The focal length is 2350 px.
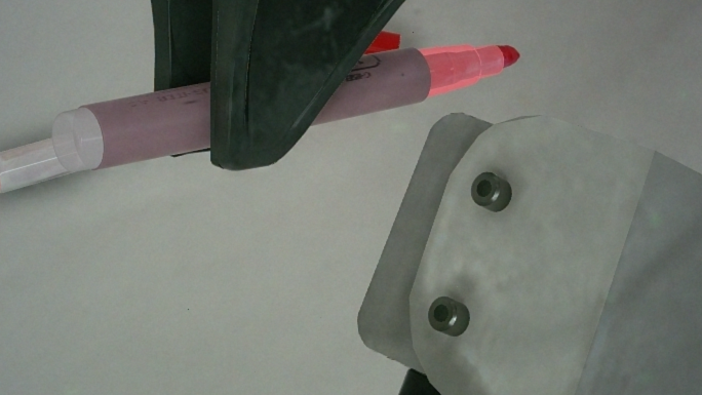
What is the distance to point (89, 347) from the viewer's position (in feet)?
1.774

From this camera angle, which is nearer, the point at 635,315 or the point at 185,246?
the point at 635,315

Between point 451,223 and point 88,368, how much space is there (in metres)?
0.185

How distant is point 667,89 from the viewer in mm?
597

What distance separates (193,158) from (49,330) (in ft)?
0.194

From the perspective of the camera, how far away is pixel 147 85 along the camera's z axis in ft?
1.916

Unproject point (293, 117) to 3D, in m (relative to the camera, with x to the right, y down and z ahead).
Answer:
(-0.011, -0.015, 0.434)

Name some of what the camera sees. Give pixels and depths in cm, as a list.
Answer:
- pink pen (89, 126): 42.0 cm
- white pen (37, 155): 55.8 cm

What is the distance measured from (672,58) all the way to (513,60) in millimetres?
136

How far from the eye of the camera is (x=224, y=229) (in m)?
0.562

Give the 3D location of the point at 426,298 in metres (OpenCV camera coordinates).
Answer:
(0.012, 0.016, 0.373)

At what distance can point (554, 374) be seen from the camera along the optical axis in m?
0.357

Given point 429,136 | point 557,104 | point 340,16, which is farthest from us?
point 557,104

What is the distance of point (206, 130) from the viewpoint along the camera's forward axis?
43.3 centimetres

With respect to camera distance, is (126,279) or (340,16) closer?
(340,16)

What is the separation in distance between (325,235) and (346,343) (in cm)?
3.0

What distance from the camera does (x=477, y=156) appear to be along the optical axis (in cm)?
37.2

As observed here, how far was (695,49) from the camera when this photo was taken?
60.5cm
